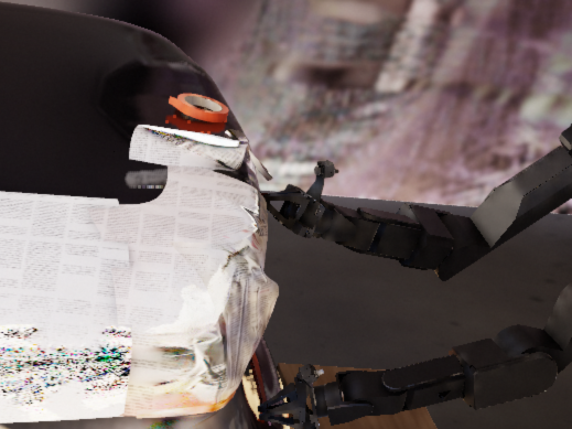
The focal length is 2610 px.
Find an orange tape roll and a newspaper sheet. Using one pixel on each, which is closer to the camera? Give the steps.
Orange tape roll: at (218, 110), depth ≈ 494.0 cm
Newspaper sheet: at (166, 374), depth ≈ 426.5 cm
Depths: 426.5 < 494.0
Closer: newspaper sheet
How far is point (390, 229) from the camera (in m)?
4.890
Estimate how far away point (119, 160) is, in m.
4.622
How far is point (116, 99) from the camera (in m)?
4.918
